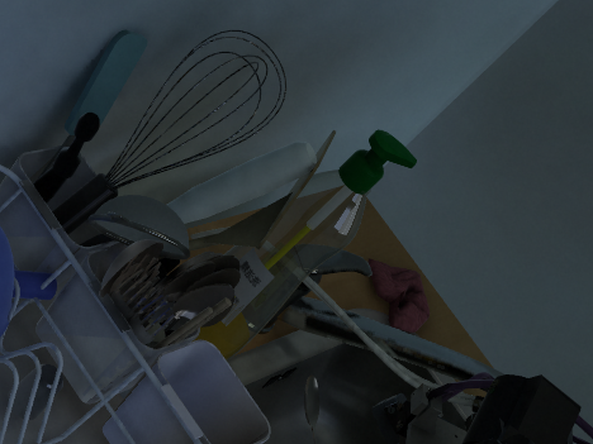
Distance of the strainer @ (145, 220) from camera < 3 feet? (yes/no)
No

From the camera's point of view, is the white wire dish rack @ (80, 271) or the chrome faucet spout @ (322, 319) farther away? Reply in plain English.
The chrome faucet spout is farther.

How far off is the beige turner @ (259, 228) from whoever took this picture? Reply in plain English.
The camera is 4.1 feet from the beige turner @ (259, 228).

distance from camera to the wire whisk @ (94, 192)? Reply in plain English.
Maybe 4.3 feet.

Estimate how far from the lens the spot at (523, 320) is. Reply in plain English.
It's about 7.0 feet away.

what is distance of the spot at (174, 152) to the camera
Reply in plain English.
It's roughly 5.2 feet from the lens.

